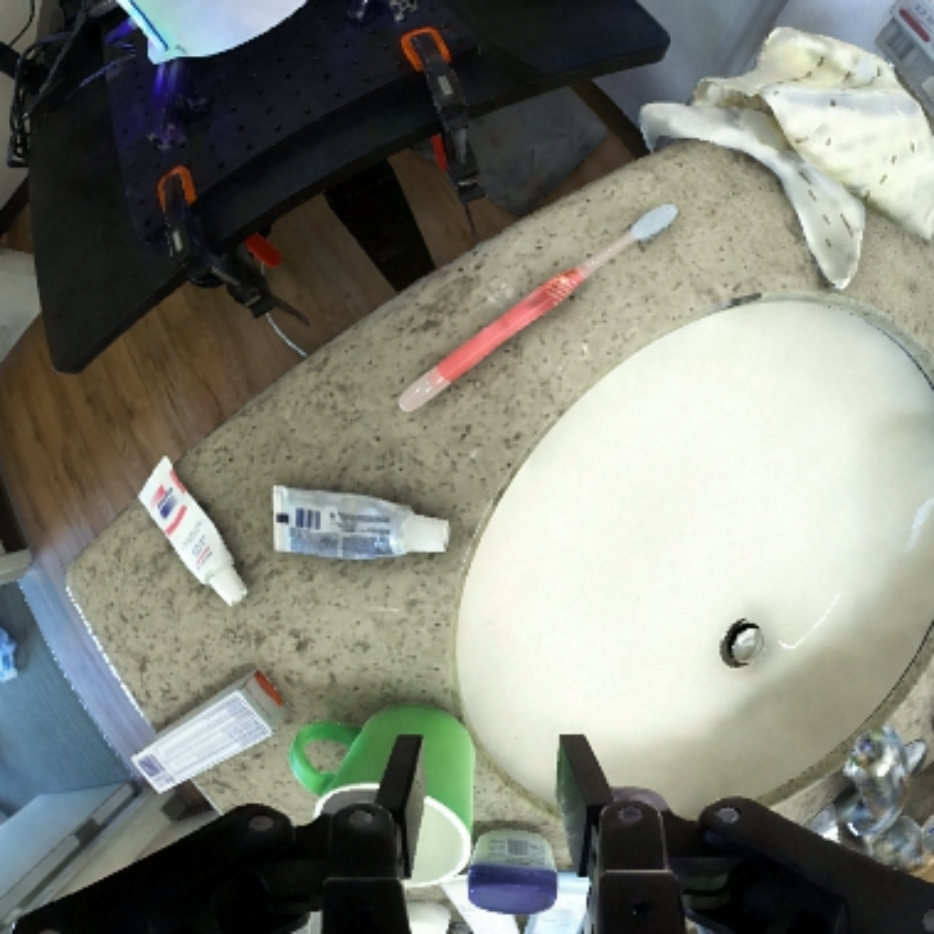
> Looking at this photo, what's the depth of the small tube seen at [363, 523]? Answer in inches.
9.8
> How wide do my fingers need to spread to hold the small tube seen at [363, 523]? Answer in inches.
1.3
> In this picture, how far from the camera is the crumpled patterned cloth? Answer in inches.
6.9
> How far from the crumpled patterned cloth seen at [819, 109] is the toiletry bottle seen at [511, 866]? Answer in inches.
18.8
